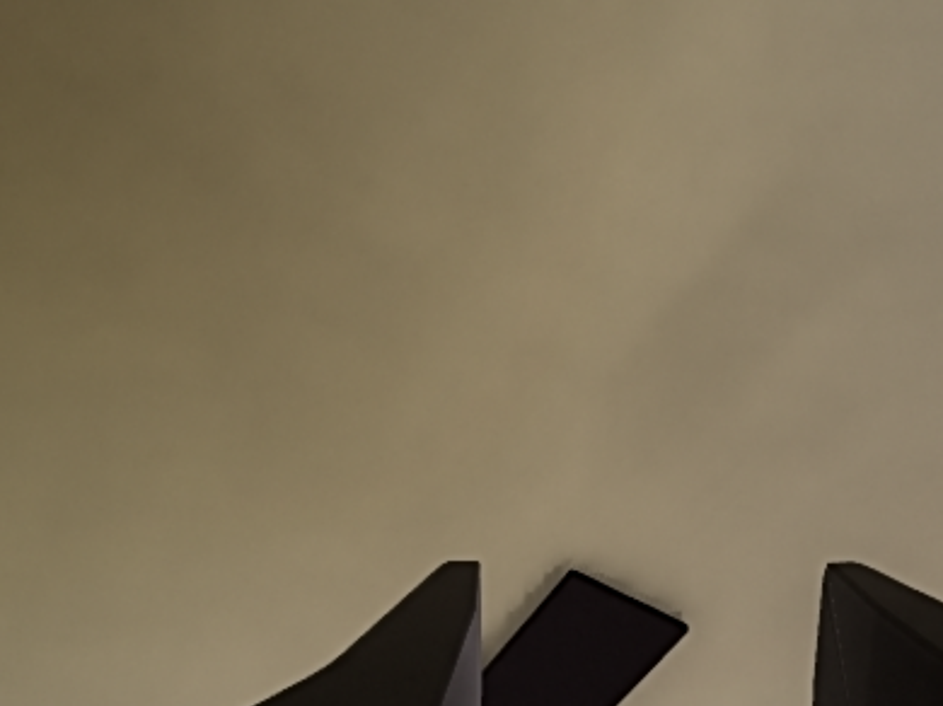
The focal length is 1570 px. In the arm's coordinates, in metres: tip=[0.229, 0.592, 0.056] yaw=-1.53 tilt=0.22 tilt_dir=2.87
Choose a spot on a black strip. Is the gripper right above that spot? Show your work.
Black strip: pixel (571, 641)
Going straight down, the gripper lands at: (647, 386)
Error right in the image ≈ -0.006 m
Error up in the image ≈ -0.034 m
Image right, in the arm's axes = (cos(yaw), sin(yaw)) = (cos(-1.53), sin(-1.53)) = (0.041, -0.999)
Image up, in the arm's axes = (-sin(yaw), cos(yaw)) = (0.999, 0.041)
Move = error right × image right + error up × image up = -0.006 × (0.041, -0.999) + (-0.034) × (0.999, 0.041) = (-0.034, 0.005) m
Goal = tip + move = (0.229, 0.592) + (-0.034, 0.005) = (0.195, 0.597) m
Length of the move = √((-0.034)² + 0.005²) = 0.034 m
Lined up (within 0.02 m)? 0.034 ≥ 0.02, so no
